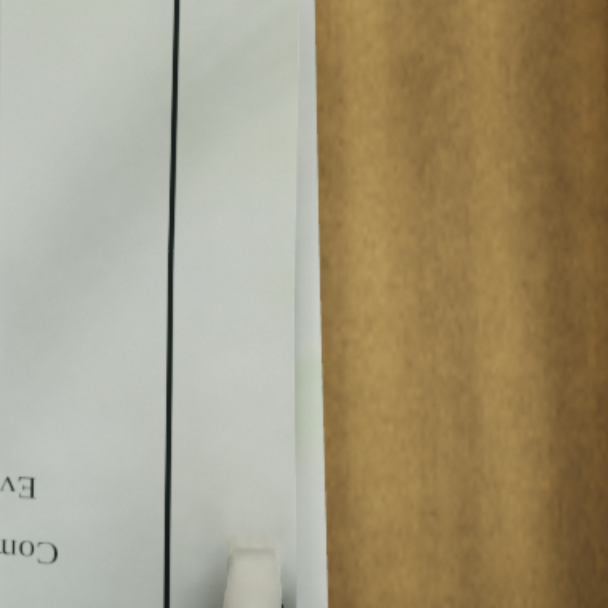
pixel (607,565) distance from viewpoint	5 in
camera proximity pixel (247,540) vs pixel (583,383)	pixel (247,540)
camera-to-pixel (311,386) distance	6 in
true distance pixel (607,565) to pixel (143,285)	4 in
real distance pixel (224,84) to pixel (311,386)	2 in
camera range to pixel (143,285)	5 in
